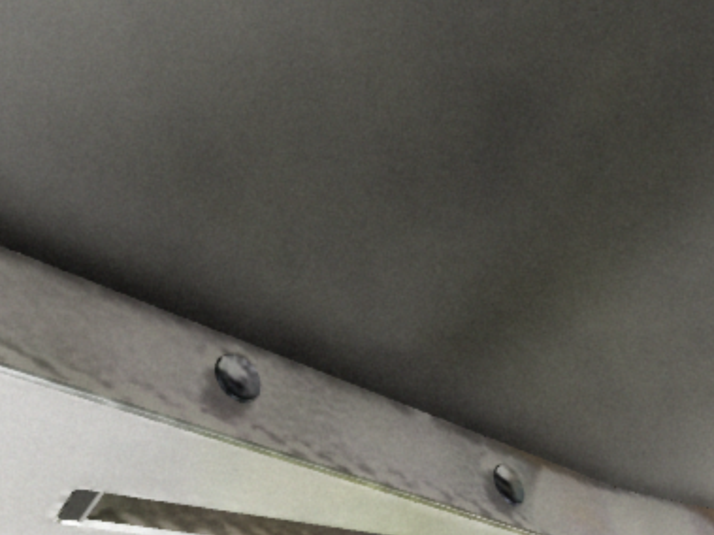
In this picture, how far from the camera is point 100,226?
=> Approx. 13.1 cm.
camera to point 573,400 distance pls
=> Approx. 18.0 cm.
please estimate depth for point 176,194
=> Approx. 12.7 cm.
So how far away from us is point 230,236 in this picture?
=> Approx. 13.5 cm.
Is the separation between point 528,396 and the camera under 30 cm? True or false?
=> True.
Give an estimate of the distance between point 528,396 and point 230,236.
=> Approx. 7.4 cm.
